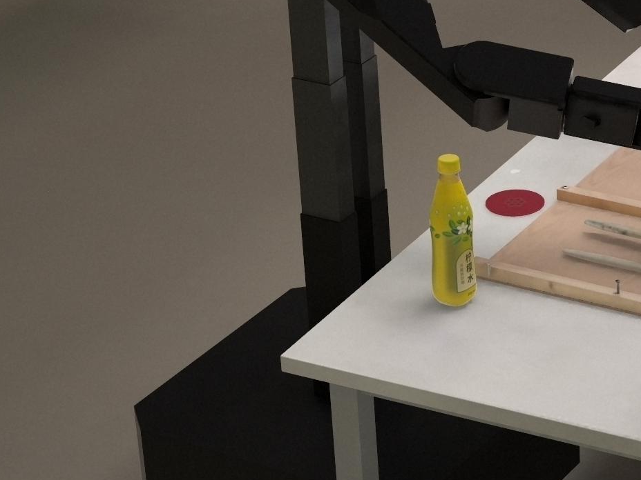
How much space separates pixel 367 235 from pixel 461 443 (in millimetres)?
386

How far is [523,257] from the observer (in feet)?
12.588

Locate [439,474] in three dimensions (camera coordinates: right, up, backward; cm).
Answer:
(19.3, -38.2, -423.0)

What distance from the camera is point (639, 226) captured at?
153.62 inches

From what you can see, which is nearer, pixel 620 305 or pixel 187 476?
pixel 620 305

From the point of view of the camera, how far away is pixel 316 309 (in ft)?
14.433

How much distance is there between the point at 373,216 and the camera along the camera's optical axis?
172.19 inches

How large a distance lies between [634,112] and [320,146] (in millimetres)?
704

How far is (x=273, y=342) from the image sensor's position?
4668 millimetres

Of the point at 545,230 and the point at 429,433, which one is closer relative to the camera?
the point at 545,230

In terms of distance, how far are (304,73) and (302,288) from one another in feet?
2.413

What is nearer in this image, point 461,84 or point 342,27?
point 461,84

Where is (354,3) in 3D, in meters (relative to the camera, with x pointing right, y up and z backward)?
(0.050, 0.347, -3.824)

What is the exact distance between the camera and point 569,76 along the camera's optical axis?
3706 mm

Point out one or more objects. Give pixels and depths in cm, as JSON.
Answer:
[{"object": "red round mat", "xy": [500, 204], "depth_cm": 400.3}, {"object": "yellow drink bottle", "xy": [447, 212], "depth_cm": 365.2}]

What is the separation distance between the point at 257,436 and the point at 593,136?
94.1 cm

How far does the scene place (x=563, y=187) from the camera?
3.998m

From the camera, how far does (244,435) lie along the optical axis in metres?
4.383
